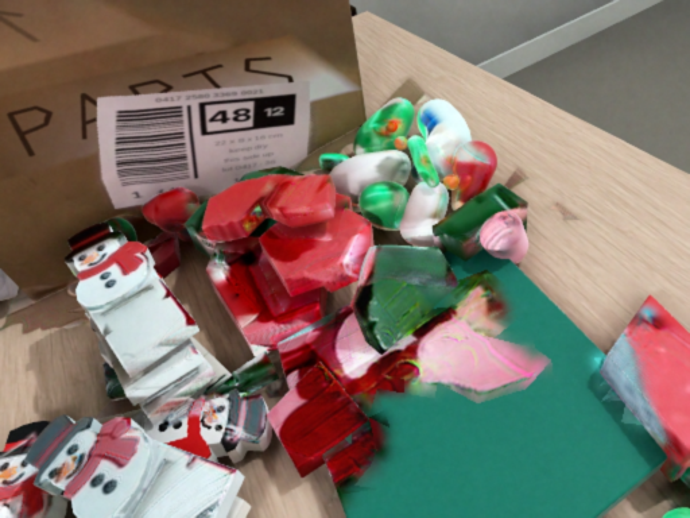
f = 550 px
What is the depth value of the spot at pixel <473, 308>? 240 mm
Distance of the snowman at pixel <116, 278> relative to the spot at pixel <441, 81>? 268 mm
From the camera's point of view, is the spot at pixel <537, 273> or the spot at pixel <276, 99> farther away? the spot at pixel <276, 99>
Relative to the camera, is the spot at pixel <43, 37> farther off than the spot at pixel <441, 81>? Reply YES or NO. NO
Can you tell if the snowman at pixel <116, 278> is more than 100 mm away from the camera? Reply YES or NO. YES
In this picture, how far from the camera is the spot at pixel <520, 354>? 221 mm
